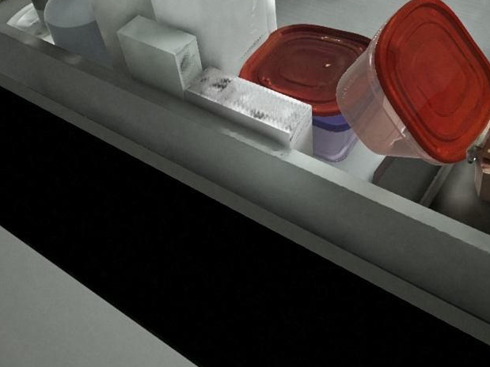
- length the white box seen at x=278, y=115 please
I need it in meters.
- Probably 0.148 metres.
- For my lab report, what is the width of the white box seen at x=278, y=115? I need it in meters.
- I'd put it at 0.052 metres.
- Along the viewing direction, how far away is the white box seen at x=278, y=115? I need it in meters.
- I'd say 0.592 metres.
